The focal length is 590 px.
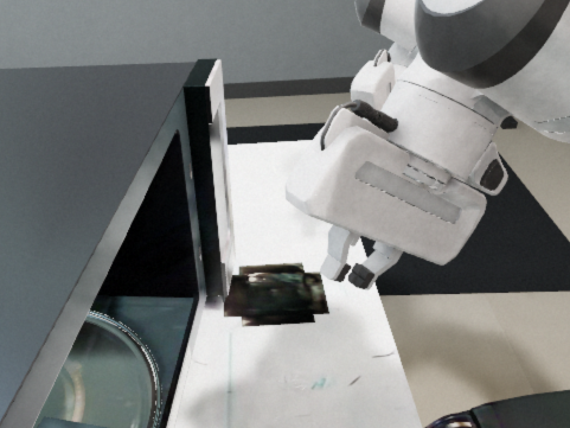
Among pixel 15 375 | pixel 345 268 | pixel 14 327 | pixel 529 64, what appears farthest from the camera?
pixel 345 268

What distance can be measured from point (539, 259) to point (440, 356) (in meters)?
0.67

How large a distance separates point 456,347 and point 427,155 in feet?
4.97

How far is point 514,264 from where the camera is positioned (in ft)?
7.24

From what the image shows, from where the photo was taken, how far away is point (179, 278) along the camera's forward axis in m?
0.75

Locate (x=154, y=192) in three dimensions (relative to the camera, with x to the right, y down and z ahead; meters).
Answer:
(-0.154, -0.025, 0.684)

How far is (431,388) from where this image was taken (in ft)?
5.58

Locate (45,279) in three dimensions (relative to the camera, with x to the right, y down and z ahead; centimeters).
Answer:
(-15.3, 4.1, 36.1)

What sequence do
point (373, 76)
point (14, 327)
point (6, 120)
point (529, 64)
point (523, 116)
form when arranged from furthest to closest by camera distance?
point (373, 76) → point (6, 120) → point (523, 116) → point (529, 64) → point (14, 327)

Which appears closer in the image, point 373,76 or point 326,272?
point 326,272

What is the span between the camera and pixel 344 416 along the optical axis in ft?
2.20

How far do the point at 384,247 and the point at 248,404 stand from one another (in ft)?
0.92

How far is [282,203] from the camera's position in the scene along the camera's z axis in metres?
1.10

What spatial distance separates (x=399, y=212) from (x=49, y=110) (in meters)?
0.38

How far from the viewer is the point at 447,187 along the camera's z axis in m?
0.51

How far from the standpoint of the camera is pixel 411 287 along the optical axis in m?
2.10

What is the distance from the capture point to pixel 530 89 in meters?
0.37

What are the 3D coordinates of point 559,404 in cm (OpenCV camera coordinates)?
(42.1, 29.6, 93.9)

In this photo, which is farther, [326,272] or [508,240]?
[508,240]

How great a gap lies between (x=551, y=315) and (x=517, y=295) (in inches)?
5.01

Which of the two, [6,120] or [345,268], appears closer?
[345,268]

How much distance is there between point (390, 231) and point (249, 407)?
1.009ft

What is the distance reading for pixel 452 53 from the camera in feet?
1.16
